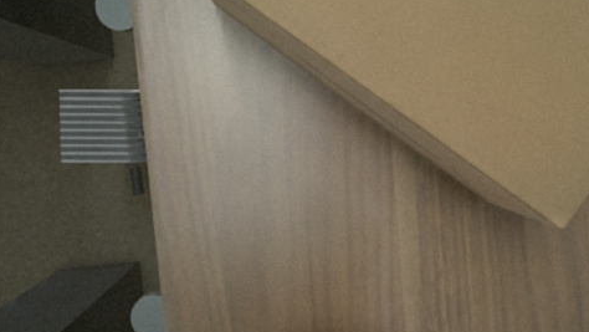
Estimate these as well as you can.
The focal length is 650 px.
pixel (521, 47) vs pixel (551, 265), which is further away
Return JSON. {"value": "pixel (551, 265)"}
Tell me the distance from the viewpoint to pixel (297, 296). Give it in mm. Return JSON. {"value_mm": 293}
Pixel (429, 116) vs pixel (174, 302), which is nearer the lens? Return JSON. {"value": "pixel (429, 116)"}
Pixel (113, 64): more than 600 mm from the lens or not? Return JSON. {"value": true}
Does pixel (206, 105) fall at a range of less than 600 mm from the camera? Return JSON. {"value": true}
How far apart are pixel (174, 302) and pixel (113, 64) in real space, point to point? Give it in mm. Return JSON. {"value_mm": 922}
